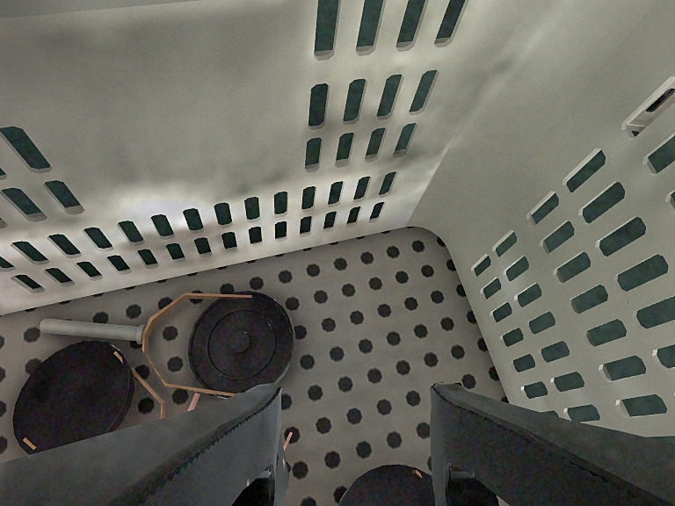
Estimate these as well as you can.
* **gap fingertips the spot at <178, 352>:** 23.9 cm.
* **hand lateral shift for the spot at <505, 42>:** Right: 6.7 cm.
* **range to the spot at <48, 80> from gripper tips:** 14.7 cm.
* **TCP to the spot at <505, 42> along tool axis:** 13.4 cm.
